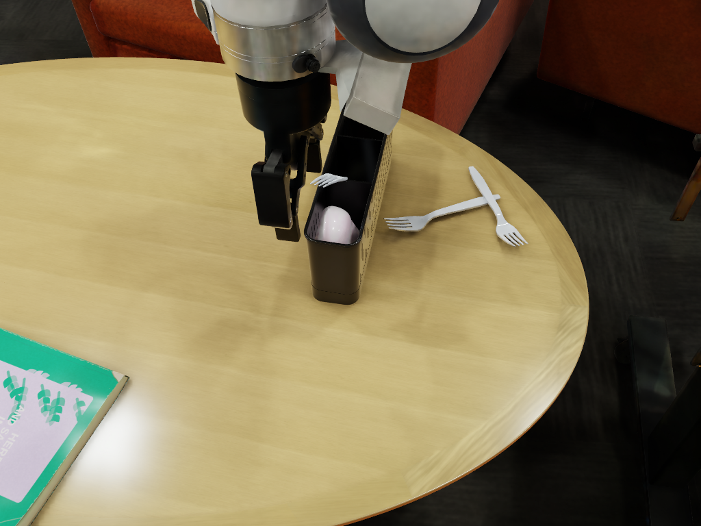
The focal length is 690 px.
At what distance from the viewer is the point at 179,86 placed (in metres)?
1.081

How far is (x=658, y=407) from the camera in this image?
1.217 m

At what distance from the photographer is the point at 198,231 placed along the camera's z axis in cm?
88.7

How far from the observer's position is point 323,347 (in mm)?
770

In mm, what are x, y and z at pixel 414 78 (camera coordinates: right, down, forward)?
(114, -330, 1237)

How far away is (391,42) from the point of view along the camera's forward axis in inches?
15.50

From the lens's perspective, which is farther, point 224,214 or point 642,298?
point 642,298

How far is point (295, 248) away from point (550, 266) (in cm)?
31.1

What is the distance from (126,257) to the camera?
2.839 ft

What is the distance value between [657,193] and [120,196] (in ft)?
4.163

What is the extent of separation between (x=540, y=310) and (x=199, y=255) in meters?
0.416

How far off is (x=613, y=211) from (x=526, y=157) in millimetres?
257

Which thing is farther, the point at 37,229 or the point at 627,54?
the point at 627,54

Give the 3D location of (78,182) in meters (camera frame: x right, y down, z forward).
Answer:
(-0.375, -0.111, 0.954)

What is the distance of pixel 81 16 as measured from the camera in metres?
1.507

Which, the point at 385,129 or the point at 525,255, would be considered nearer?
the point at 385,129

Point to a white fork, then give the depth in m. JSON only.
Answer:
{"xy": [502, 227], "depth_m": 0.865}

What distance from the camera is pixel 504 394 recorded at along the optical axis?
0.725 meters
